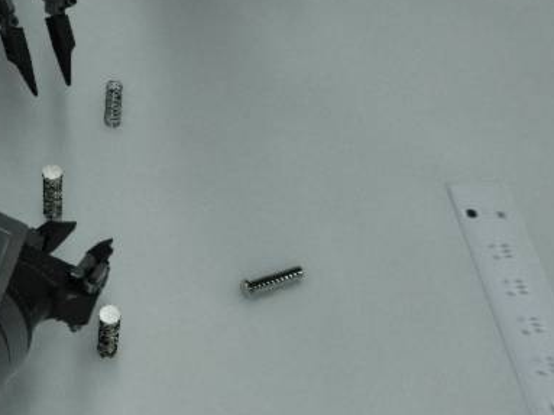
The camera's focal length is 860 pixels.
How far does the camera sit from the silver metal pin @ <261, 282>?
29.7in
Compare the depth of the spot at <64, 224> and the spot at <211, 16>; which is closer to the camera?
the spot at <64, 224>
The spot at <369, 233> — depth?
32.7in
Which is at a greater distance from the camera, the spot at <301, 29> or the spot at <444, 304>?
the spot at <301, 29>
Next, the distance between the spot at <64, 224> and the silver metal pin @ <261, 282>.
7.2in
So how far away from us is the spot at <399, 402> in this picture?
28.6in
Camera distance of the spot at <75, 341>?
27.5in
